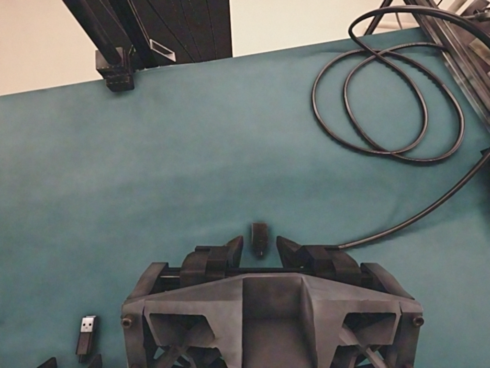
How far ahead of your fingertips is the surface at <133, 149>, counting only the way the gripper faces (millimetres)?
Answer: 64
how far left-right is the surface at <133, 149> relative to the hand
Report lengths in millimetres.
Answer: 161 left
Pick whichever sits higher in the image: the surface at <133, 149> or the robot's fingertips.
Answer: the surface at <133, 149>
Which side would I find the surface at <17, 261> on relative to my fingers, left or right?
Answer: left
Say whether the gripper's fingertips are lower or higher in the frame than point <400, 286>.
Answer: higher
